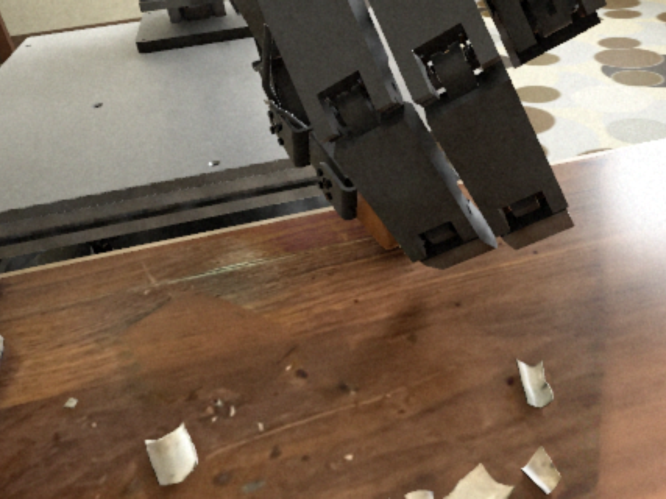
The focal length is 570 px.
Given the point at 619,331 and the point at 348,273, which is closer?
the point at 619,331

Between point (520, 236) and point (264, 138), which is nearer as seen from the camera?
point (520, 236)

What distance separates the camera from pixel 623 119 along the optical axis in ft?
4.523

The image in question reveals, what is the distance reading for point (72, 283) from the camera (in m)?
0.255

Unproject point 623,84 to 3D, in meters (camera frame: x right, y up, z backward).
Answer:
(0.815, 0.462, -1.558)

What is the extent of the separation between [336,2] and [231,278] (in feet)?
0.415

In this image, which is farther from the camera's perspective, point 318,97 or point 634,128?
point 634,128

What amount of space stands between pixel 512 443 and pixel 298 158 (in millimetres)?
169

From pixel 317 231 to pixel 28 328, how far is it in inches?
4.96

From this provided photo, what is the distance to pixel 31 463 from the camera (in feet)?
0.585

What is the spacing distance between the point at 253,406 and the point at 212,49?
65.5cm

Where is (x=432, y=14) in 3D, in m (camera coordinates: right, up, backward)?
(0.026, 0.062, -0.148)

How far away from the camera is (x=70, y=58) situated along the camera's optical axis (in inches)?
30.62

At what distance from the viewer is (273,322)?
21.9 cm

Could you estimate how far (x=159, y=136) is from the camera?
0.522 m

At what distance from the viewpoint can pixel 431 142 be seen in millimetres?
180

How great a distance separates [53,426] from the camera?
0.189 meters
